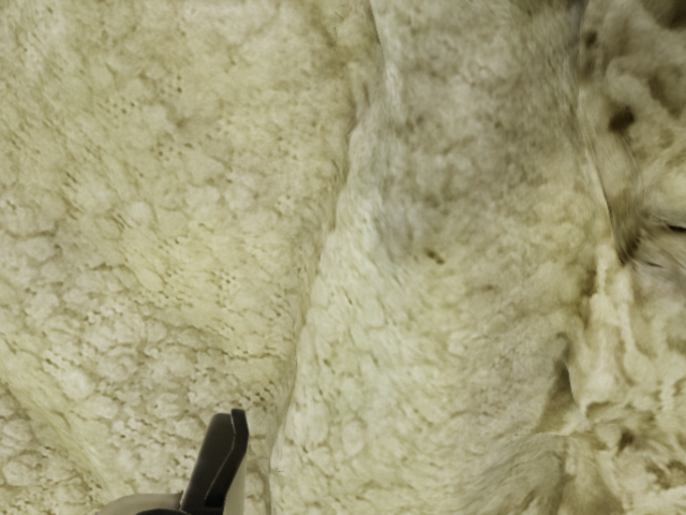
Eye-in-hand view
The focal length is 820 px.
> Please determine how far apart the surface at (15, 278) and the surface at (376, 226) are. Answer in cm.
Somewhere around 13.8 cm.
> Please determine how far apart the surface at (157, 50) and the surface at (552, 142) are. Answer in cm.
Somewhere around 12.0 cm.
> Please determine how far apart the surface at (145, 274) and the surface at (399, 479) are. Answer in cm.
Somewhere around 11.5 cm.
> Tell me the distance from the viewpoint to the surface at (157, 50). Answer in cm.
That's 24.8 cm.
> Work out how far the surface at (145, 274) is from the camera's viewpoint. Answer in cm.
Roughly 28.7 cm from the viewpoint.
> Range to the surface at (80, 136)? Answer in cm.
It's roughly 26.9 cm from the lens.
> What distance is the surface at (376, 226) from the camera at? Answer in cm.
It's roughly 21.6 cm from the lens.
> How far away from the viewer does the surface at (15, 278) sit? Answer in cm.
I'd say 28.1 cm.
